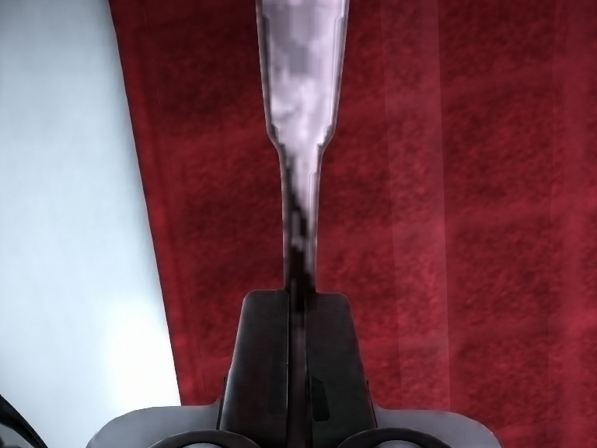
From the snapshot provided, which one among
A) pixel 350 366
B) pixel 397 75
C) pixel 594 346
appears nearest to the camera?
pixel 350 366

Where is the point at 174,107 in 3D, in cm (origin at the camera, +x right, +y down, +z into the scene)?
(-3.0, -2.8, 16.1)

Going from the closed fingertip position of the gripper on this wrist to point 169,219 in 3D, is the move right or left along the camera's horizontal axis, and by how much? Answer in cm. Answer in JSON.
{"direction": "left", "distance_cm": 3.3}

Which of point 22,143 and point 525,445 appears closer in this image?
point 22,143

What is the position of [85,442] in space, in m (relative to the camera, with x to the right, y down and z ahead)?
(-0.063, 0.064, 0.198)

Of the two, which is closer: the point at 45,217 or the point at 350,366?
the point at 350,366

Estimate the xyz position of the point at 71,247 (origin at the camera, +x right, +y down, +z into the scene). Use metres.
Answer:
(-0.061, 0.006, 0.179)

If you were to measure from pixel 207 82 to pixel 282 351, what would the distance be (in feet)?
0.328

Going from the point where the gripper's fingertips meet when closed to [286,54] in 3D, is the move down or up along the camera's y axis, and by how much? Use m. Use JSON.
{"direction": "up", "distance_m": 0.039}

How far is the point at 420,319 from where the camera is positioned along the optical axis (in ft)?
0.594

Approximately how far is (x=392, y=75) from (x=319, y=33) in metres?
0.086

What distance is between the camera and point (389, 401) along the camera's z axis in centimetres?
18.9

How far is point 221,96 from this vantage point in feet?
0.532

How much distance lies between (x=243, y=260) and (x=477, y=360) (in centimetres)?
7.1

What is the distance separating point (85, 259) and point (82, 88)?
4.6 cm

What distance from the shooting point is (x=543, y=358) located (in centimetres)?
18.5

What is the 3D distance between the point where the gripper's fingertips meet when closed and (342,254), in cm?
7.9

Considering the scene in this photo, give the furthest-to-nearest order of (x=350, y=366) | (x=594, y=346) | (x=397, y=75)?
1. (x=594, y=346)
2. (x=397, y=75)
3. (x=350, y=366)

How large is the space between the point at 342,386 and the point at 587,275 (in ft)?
0.431

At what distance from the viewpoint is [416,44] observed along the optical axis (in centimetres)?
15.9

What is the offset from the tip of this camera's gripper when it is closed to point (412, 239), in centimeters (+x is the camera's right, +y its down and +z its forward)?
(3.0, -1.5, 7.6)

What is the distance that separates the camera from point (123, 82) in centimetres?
16.6

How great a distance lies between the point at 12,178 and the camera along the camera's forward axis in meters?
0.173

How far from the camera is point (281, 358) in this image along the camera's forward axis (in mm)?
74

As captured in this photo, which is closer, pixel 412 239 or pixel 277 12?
pixel 277 12

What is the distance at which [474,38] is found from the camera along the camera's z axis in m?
0.159

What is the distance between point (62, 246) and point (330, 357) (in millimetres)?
124
